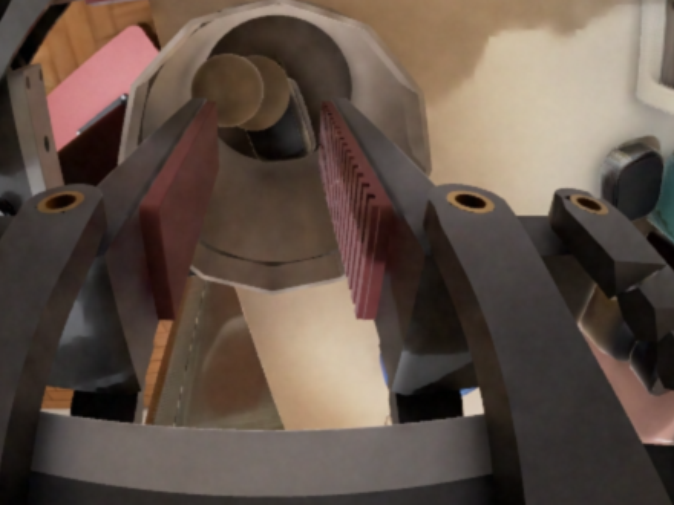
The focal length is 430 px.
How far from the camera would you say the small black case seen at x=636, y=169 is, in mm? Digits only.
205
At what distance from the camera does the beige round knob seen at x=259, y=83 appear, in mm? Digits only.
134
What's the length of the vector from the beige round knob seen at x=259, y=83 to the small black case seen at x=636, y=169, in mm? Digits only.
212
Which of the spot at x=85, y=210 and the spot at x=166, y=300 is at the greater distance from the camera?
spot at x=166, y=300
Camera distance of the spot at x=667, y=2, in mm? Digits only.
154
Please estimate how far the spot at x=628, y=185 lies from the spot at x=363, y=201. Answer in mm. Digits only.
222
